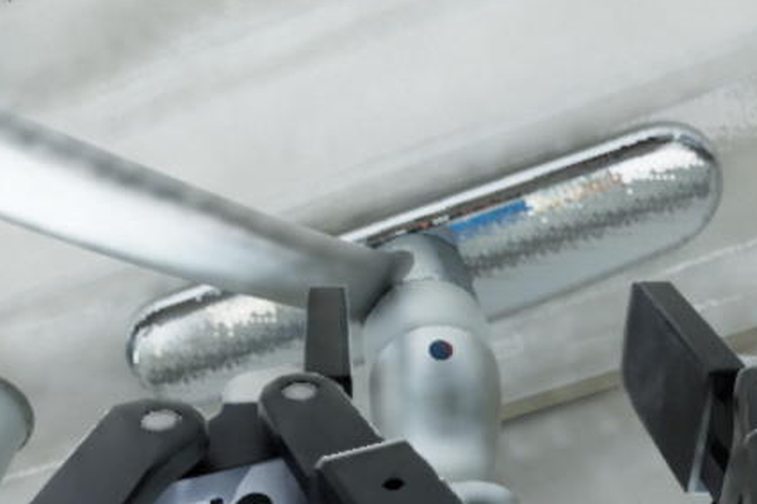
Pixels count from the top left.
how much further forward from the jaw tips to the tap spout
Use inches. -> 2.8 inches
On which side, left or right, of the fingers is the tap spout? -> Left
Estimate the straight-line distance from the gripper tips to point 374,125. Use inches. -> 9.8 inches
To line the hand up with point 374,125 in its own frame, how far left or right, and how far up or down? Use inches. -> Left 0.3 inches, down 0.7 inches
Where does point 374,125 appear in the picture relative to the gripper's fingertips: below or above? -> Above
